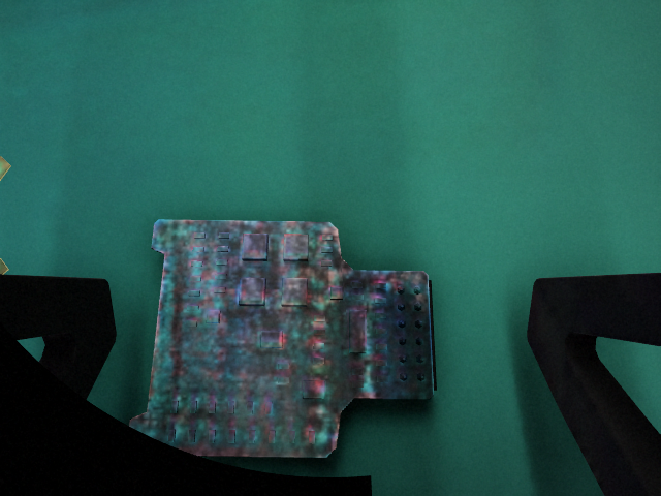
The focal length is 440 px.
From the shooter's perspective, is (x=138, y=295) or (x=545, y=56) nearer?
(x=138, y=295)

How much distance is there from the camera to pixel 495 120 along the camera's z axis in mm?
126

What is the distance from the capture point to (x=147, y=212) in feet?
0.385

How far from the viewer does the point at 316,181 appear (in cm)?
12.0

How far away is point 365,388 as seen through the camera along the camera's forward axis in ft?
0.327

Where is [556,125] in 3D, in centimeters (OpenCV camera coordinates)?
(6.5, -3.5, 12.6)

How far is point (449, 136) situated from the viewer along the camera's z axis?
4.90 inches

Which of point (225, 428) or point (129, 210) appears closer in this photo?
point (225, 428)

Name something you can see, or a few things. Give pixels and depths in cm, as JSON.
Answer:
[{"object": "circuit board", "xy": [261, 287], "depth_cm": 10.3}]

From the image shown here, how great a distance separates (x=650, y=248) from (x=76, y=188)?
155 millimetres

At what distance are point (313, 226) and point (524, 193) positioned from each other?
59 mm

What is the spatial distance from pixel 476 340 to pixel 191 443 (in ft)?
0.234

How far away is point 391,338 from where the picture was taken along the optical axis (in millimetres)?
103

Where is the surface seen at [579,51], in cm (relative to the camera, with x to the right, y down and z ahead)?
(7.6, -6.0, 13.3)

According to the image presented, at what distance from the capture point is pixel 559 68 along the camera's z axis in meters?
0.131

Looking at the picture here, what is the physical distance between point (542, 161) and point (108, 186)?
0.120 metres

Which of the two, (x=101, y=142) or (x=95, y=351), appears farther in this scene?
(x=101, y=142)

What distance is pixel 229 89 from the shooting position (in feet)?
0.418
